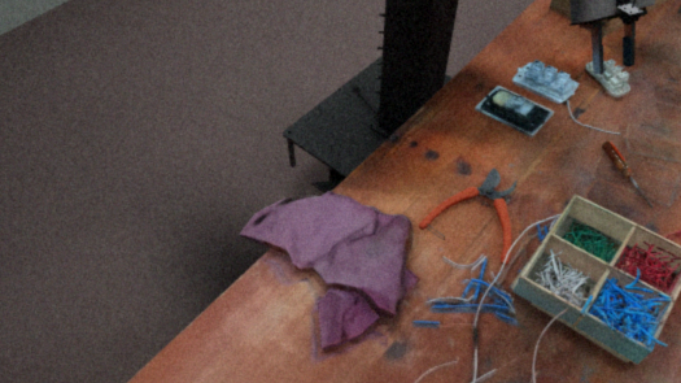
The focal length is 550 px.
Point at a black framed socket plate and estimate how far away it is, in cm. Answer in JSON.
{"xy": [511, 109], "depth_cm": 104.4}
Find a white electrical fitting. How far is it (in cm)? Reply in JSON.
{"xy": [536, 74], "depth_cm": 109.1}
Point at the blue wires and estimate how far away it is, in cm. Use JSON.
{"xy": [616, 292], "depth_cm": 77.5}
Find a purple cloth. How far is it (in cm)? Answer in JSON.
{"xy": [340, 235], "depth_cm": 86.9}
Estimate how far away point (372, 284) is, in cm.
81.5
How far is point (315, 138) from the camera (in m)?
1.76
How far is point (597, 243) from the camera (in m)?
0.85
